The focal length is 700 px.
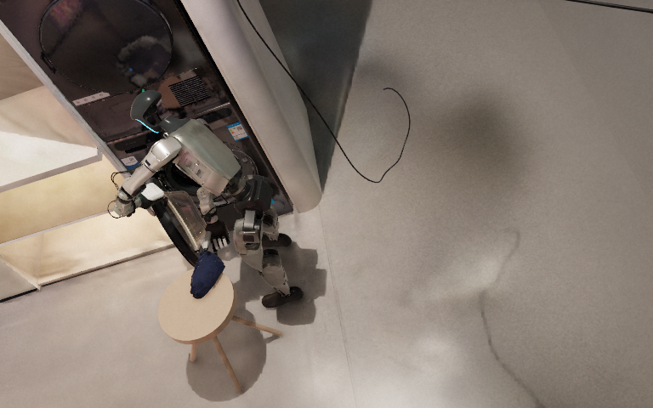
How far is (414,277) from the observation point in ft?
10.527

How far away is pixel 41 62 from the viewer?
2.643m

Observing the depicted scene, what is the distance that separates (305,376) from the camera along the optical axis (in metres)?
3.077

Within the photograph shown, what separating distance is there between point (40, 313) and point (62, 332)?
214mm

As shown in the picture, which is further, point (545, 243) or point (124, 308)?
point (124, 308)

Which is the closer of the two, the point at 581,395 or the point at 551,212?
the point at 581,395

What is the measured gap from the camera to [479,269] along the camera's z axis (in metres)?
3.143

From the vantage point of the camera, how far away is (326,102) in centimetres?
401.2

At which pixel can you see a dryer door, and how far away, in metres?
(86,54), 2.592 metres

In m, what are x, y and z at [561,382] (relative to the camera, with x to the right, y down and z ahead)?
(0.930, 0.705, 2.762)

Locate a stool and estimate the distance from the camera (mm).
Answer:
(189, 320), 2856 mm

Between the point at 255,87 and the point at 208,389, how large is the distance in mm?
1374

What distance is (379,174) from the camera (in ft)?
11.828

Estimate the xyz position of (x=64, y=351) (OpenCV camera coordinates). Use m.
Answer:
(-1.322, 0.743, 3.519)

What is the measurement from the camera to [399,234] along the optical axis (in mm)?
3366

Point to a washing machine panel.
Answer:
(139, 142)

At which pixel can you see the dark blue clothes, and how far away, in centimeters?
(204,274), 290.0 centimeters

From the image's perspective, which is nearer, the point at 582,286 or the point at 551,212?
the point at 582,286

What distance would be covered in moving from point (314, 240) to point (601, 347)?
1407 millimetres

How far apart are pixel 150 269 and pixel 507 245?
5.985 feet

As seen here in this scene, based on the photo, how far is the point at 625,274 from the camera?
9.650 feet
